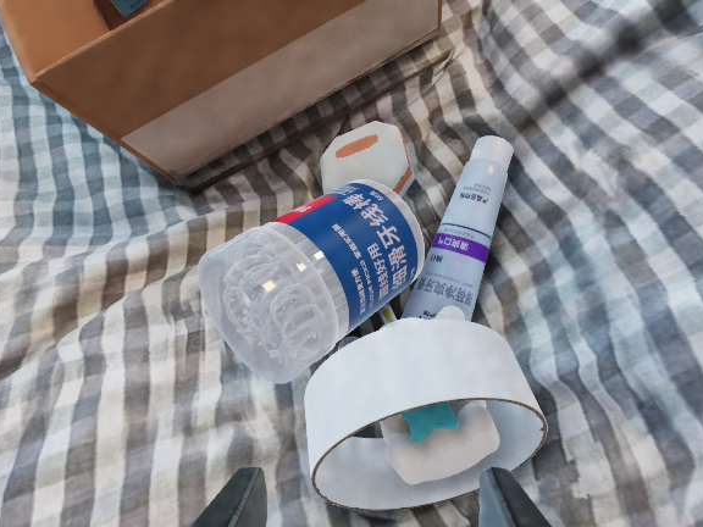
Operator: How far away from the viewer does the point at column 54, row 349 sit? (in centimeters) Spell it out.
Robot: twenty-one centimetres
Operator: What distance is the small white tube @ column 459, row 238 from the camera at? (in centimeters) Spell it out.
Robot: twenty-three centimetres
Operator: Is the clear plastic container @ column 372, row 234 at less than 10 centimetres from the camera? Yes or no?
Robot: no
